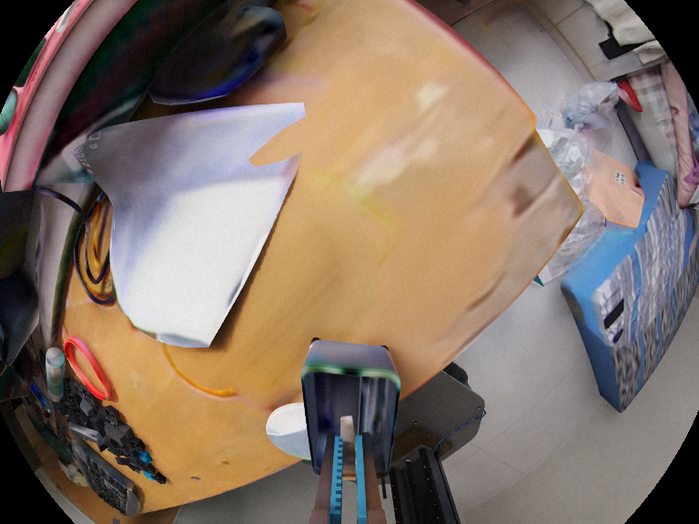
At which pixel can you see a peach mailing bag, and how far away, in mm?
[612, 175], 676 mm

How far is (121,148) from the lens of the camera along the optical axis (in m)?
0.098

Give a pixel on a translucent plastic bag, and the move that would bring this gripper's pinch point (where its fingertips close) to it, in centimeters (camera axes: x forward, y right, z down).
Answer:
(599, 113), offset (46.9, 100.7, -69.2)

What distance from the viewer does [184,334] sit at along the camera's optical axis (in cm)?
13.6

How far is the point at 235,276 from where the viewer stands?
0.436ft

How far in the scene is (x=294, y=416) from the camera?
0.499 ft

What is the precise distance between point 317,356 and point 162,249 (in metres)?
0.109

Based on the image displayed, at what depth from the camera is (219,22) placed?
0.085 meters

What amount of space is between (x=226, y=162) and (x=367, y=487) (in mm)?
164

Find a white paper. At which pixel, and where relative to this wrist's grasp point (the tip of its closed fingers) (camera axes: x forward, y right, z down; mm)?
(181, 287), offset (21, -98, -78)

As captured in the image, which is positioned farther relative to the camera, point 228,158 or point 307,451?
point 307,451

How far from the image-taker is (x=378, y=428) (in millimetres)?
151

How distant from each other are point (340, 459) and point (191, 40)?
217mm

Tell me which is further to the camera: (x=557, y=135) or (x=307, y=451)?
(x=557, y=135)

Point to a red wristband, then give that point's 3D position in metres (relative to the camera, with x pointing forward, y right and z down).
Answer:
(98, 373), at (0.149, -0.237, 0.106)

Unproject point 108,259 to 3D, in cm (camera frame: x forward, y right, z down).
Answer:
(12.8, -16.8, -0.2)

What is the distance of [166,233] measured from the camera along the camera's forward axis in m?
0.127

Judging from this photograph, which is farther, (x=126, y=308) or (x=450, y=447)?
(x=450, y=447)

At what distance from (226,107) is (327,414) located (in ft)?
0.621

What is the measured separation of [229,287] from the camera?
13.3 centimetres

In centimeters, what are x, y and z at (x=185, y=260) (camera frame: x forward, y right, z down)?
(12.9, -9.4, -0.1)
